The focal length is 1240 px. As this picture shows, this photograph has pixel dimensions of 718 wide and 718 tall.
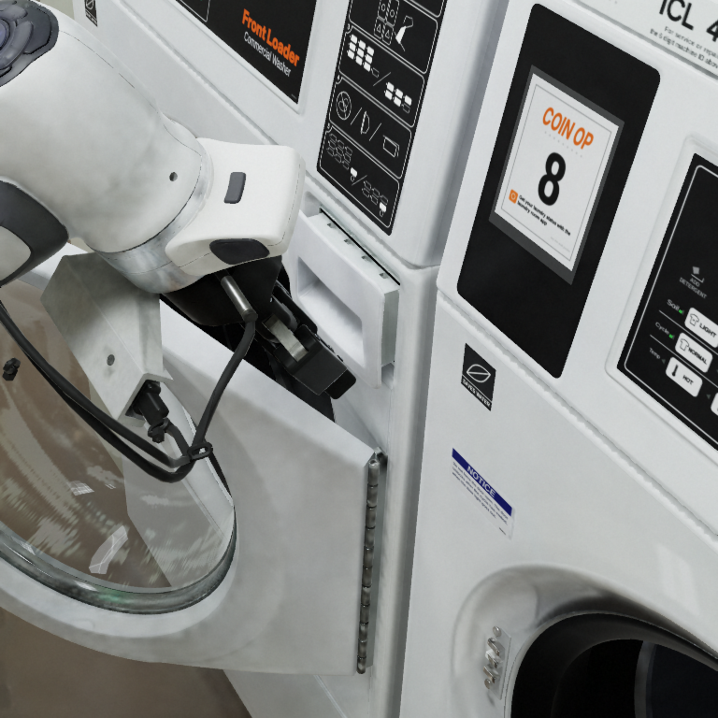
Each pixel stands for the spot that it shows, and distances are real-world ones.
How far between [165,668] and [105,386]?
1.025m

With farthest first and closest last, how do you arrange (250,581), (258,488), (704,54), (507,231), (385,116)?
(250,581), (258,488), (385,116), (507,231), (704,54)

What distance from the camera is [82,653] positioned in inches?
65.94

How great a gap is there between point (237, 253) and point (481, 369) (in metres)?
0.197

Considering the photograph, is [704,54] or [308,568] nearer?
[704,54]

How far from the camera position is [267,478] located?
992 mm

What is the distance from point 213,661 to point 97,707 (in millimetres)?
506

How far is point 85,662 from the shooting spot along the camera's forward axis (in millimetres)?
1663

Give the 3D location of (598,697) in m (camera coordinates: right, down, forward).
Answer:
(0.200, 0.283, 1.031)

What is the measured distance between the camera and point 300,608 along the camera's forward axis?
107.4cm

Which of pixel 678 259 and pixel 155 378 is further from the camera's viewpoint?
pixel 155 378

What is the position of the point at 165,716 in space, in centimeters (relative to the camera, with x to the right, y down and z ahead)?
(-25.0, 46.3, 160.0)

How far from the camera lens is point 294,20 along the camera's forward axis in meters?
0.924

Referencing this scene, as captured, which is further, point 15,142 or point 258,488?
point 258,488

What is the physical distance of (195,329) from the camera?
977mm

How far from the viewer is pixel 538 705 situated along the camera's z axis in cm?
95.4

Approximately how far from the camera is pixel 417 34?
2.625 ft

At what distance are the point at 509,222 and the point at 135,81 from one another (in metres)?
0.240

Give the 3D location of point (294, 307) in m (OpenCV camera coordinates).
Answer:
(-0.042, -0.034, 0.803)

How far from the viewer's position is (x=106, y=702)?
1614mm

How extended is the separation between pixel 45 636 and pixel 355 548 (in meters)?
0.837

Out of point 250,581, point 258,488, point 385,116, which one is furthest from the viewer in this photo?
point 250,581

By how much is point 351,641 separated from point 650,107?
1.973 ft
